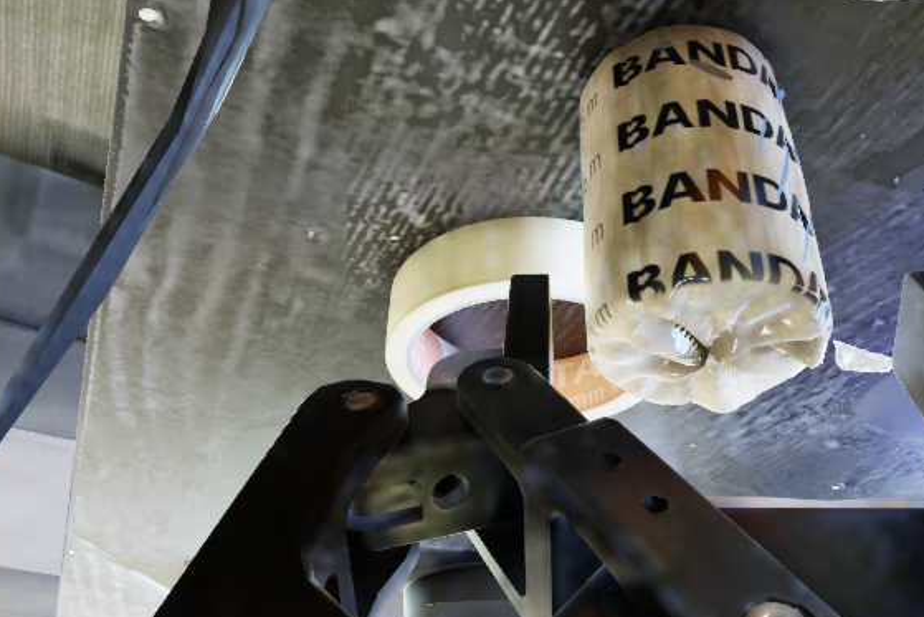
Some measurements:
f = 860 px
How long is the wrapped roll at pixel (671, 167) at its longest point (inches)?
3.5

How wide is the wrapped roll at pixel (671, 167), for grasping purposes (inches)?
1.9

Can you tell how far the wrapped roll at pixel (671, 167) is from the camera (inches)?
6.9

